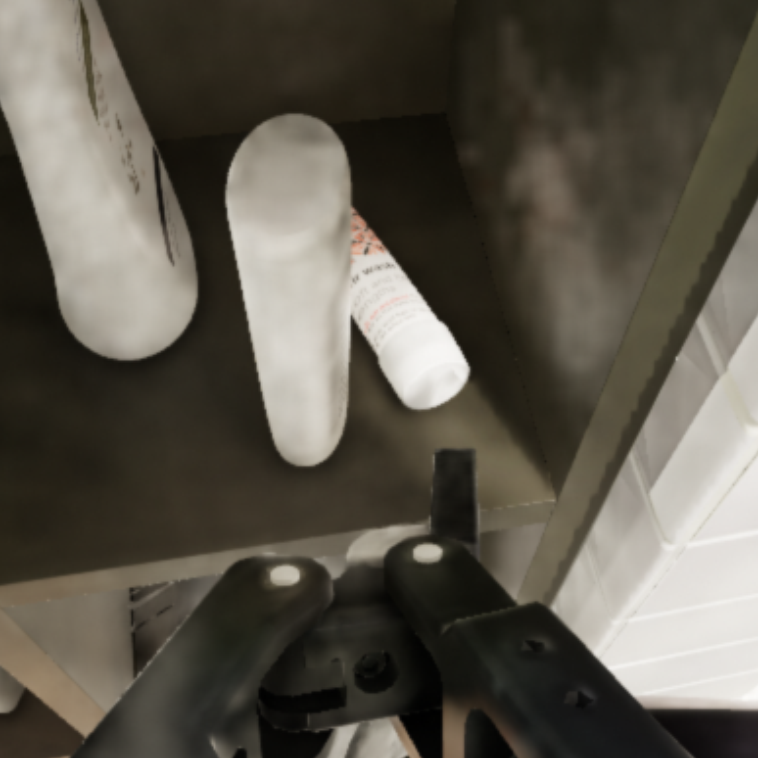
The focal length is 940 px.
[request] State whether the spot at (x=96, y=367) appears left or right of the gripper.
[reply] Left
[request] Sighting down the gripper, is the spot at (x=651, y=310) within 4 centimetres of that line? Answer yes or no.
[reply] Yes
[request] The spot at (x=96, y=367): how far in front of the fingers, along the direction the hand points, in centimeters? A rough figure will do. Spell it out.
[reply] Seventeen centimetres
